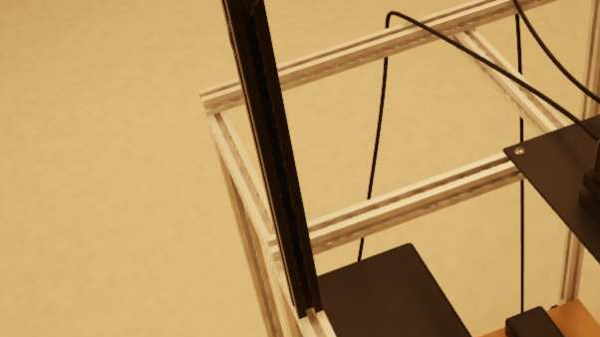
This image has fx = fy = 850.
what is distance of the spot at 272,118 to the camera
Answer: approximately 0.51 m
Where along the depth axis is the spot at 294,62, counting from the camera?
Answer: approximately 0.84 m
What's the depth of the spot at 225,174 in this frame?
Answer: approximately 0.88 m
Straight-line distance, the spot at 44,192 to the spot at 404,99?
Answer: approximately 0.77 m
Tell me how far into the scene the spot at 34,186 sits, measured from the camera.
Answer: approximately 1.76 m
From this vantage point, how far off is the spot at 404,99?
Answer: approximately 1.80 m
